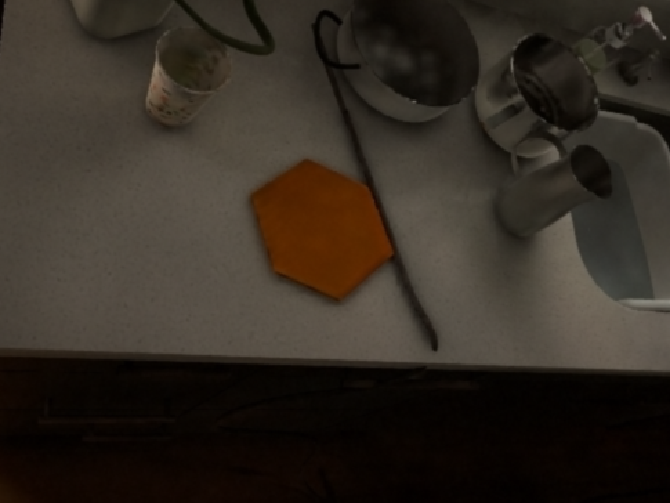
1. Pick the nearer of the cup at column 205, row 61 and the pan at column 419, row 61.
The cup.
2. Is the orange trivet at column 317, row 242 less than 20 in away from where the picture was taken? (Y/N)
N.
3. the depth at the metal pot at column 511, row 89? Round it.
45 in.
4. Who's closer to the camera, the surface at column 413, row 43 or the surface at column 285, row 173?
The surface at column 285, row 173.
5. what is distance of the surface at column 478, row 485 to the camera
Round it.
81 in.
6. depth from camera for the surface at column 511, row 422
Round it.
75 in.
